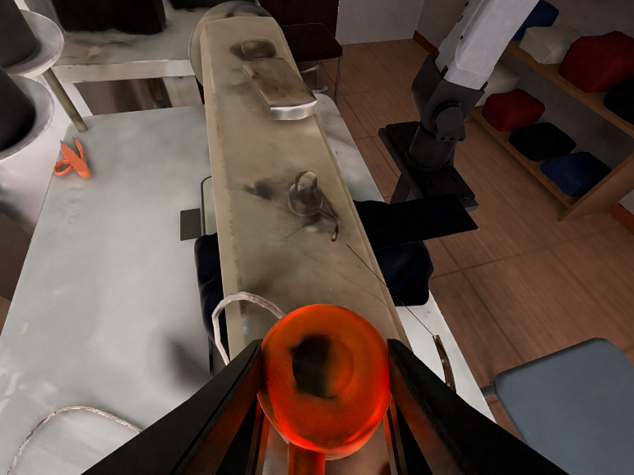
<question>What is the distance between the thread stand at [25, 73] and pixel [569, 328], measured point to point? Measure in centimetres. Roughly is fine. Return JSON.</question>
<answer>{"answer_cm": 179}</answer>
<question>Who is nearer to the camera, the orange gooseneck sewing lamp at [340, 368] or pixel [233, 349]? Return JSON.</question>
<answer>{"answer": "orange gooseneck sewing lamp at [340, 368]"}</answer>
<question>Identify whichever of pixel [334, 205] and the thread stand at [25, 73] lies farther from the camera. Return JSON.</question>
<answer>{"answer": "thread stand at [25, 73]"}</answer>
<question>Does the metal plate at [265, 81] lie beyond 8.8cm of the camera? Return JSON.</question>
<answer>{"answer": true}</answer>
